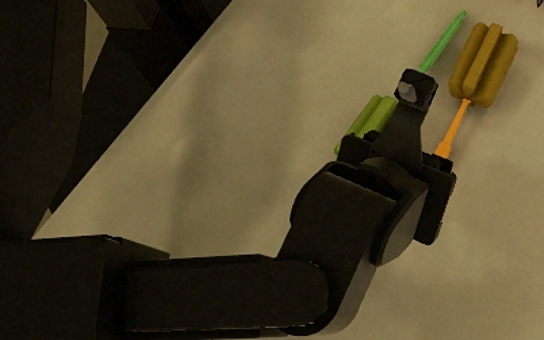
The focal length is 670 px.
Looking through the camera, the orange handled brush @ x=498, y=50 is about 69 cm away.
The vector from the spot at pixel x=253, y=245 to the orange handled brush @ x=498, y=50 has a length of 34 cm.
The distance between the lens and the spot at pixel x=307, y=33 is 82 cm.
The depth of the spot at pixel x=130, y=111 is 145 cm.
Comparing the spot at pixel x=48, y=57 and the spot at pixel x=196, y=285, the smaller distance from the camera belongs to the spot at pixel x=196, y=285.
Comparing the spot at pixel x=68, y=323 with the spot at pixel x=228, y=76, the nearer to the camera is the spot at pixel x=68, y=323.
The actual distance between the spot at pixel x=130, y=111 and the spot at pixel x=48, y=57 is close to 85 cm.
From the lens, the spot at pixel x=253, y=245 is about 72 cm away.
